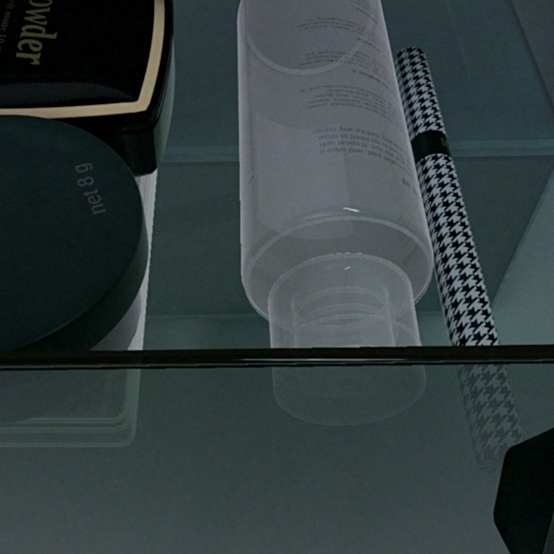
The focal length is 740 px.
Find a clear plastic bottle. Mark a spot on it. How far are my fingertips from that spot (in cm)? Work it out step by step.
Where the fingertips would meet: pixel (242, 433), depth ~ 9.9 cm
Clear plastic bottle: pixel (340, 112), depth ~ 15.4 cm
Forward = object depth - fingertip depth = 15.4 - 9.9 = 5.5 cm
Right of the fingertips ~ 2.2 cm
Down from the fingertips ~ -5.9 cm
Distance = sqrt(forward**2 + right**2 + down**2) = sqrt(5.5**2 + 2.2**2 + (-5.9)**2) = 8.4 cm
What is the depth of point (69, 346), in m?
0.13
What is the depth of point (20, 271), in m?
0.13
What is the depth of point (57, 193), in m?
0.14
